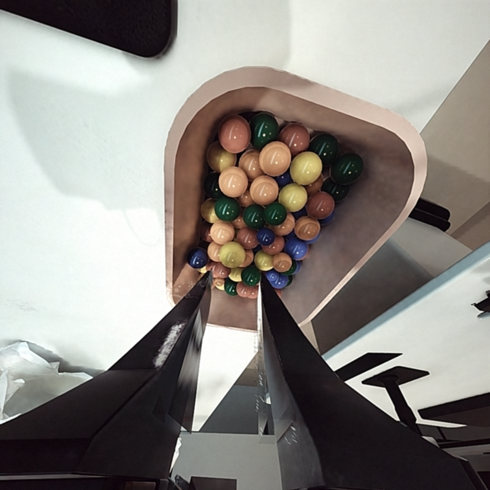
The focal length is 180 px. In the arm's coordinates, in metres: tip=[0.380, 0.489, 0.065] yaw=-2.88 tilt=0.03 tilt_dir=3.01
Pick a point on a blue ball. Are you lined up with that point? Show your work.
Blue ball: at (202, 260)
Spot straight below the gripper: (236, 262)
Error right in the picture ≈ -0.026 m
Error up in the picture ≈ -0.009 m
Picture right, in the arm's axes = (cos(yaw), sin(yaw)) = (cos(-2.88), sin(-2.88)) = (-0.966, -0.259)
Picture up, in the arm's axes = (-sin(yaw), cos(yaw)) = (0.259, -0.966)
Move = error right × picture right + error up × picture up = -0.026 × (-0.966, -0.259) + (-0.009) × (0.259, -0.966) = (0.023, 0.015) m
New position = tip + move = (0.380, 0.489) + (0.023, 0.015) = (0.403, 0.504) m
Distance to move = √(0.023² + 0.015²) = 0.027 m
Lined up (within 0.02 m)? 0.027 ≥ 0.02, so no
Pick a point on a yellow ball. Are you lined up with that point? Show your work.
Yellow ball: at (227, 254)
Spot straight below the gripper: (236, 262)
Error right in the picture ≈ -0.006 m
Error up in the picture ≈ 0.005 m
Picture right, in the arm's axes = (cos(yaw), sin(yaw)) = (cos(-2.88), sin(-2.88)) = (-0.966, -0.259)
Picture up, in the arm's axes = (-sin(yaw), cos(yaw)) = (0.259, -0.966)
Move = error right × picture right + error up × picture up = -0.006 × (-0.966, -0.259) + 0.005 × (0.259, -0.966) = (0.007, -0.003) m
New position = tip + move = (0.380, 0.489) + (0.007, -0.003) = (0.387, 0.486) m
Distance to move = √(0.007² + (-0.003)²) = 0.008 m
Lined up (within 0.02 m)? 0.008 < 0.02, so yes
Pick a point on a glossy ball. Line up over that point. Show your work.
Glossy ball: at (309, 228)
Spot straight below the gripper: (236, 262)
Error right in the picture ≈ 0.048 m
Error up in the picture ≈ 0.018 m
Picture right, in the arm's axes = (cos(yaw), sin(yaw)) = (cos(-2.88), sin(-2.88)) = (-0.966, -0.259)
Picture up, in the arm's axes = (-sin(yaw), cos(yaw)) = (0.259, -0.966)
Move = error right × picture right + error up × picture up = 0.048 × (-0.966, -0.259) + 0.018 × (0.259, -0.966) = (-0.042, -0.030) m
New position = tip + move = (0.380, 0.489) + (-0.042, -0.030) = (0.338, 0.459) m
Distance to move = √((-0.042)² + (-0.030)²) = 0.052 m
Lined up before moving (within 0.02 m)? 0.052 ≥ 0.02, so no
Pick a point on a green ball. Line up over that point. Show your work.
Green ball: at (344, 172)
Spot straight below the gripper: (236, 262)
Error right in the picture ≈ 0.061 m
Error up in the picture ≈ 0.053 m
Picture right, in the arm's axes = (cos(yaw), sin(yaw)) = (cos(-2.88), sin(-2.88)) = (-0.966, -0.259)
Picture up, in the arm's axes = (-sin(yaw), cos(yaw)) = (0.259, -0.966)
Move = error right × picture right + error up × picture up = 0.061 × (-0.966, -0.259) + 0.053 × (0.259, -0.966) = (-0.045, -0.067) m
New position = tip + move = (0.380, 0.489) + (-0.045, -0.067) = (0.335, 0.422) m
Distance to move = √((-0.045)² + (-0.067)²) = 0.081 m
Lined up before moving (within 0.02 m)? 0.081 ≥ 0.02, so no
